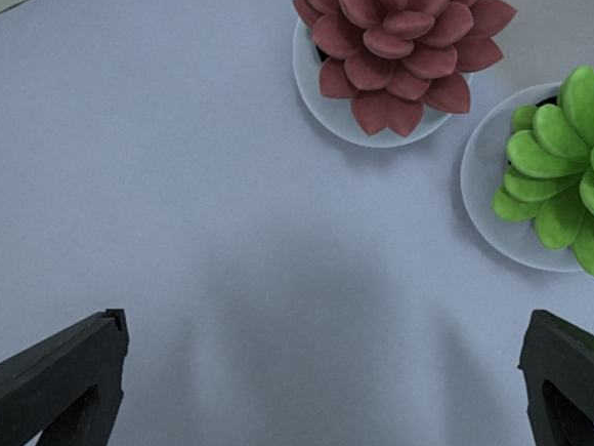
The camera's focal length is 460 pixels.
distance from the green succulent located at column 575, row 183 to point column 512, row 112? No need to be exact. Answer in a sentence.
The straight-line distance between the green succulent located at column 575, row 183 and point column 512, row 112 is 3 centimetres.
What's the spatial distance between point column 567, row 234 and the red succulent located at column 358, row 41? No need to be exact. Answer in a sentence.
The Euclidean distance from point column 567, row 234 to the red succulent located at column 358, row 41 measures 8 centimetres.
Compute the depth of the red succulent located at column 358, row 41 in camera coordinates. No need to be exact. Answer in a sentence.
From the viewpoint of this photo, the red succulent located at column 358, row 41 is 13 centimetres away.
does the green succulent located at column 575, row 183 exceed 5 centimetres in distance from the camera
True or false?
true
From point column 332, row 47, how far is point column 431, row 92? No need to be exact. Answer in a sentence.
The estimated distance from point column 431, row 92 to point column 332, row 47 is 3 centimetres.
